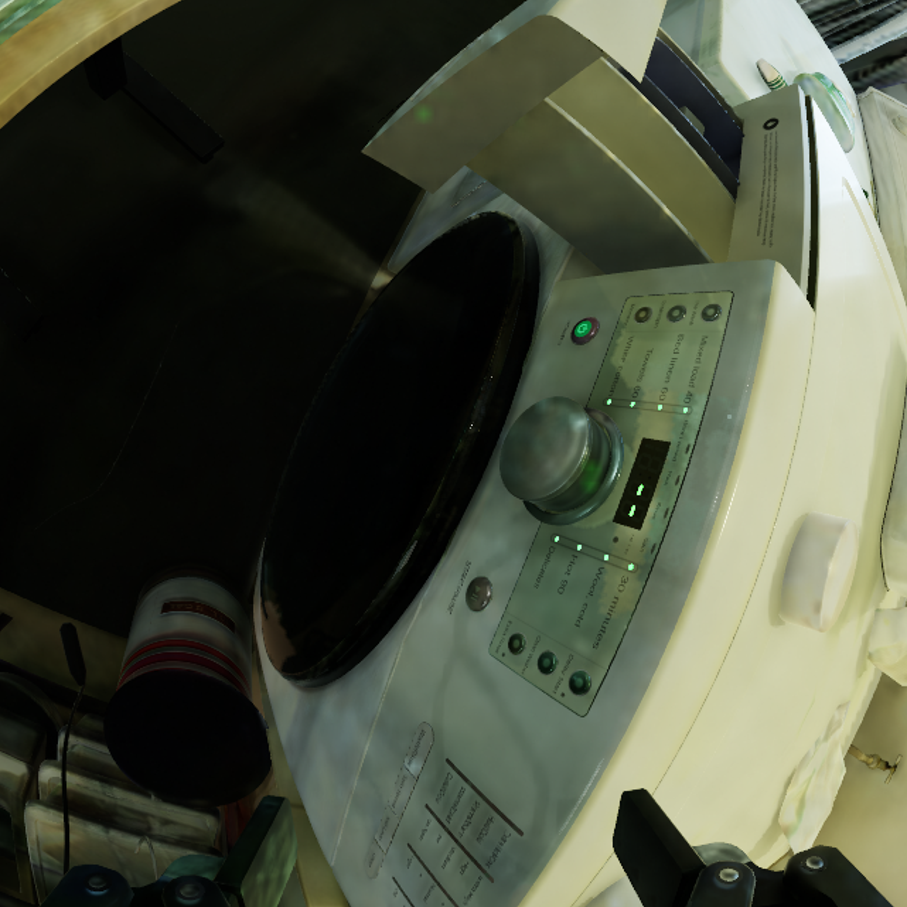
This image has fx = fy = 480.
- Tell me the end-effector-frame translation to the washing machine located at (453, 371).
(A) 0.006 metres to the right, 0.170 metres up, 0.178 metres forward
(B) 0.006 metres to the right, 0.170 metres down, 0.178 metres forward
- A
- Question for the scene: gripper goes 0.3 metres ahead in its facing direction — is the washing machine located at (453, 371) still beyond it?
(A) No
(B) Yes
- A
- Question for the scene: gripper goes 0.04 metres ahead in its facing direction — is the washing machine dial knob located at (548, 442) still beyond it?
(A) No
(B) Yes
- B
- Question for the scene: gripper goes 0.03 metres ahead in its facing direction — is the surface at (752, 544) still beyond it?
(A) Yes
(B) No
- A
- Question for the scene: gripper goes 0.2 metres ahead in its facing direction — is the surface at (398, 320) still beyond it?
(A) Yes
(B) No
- A
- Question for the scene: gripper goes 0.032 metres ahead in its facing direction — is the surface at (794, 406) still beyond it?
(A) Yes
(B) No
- A
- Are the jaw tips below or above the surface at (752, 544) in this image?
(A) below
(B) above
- A
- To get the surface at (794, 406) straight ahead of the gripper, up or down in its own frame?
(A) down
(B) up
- B
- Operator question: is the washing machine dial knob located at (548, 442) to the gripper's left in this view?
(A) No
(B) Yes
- A
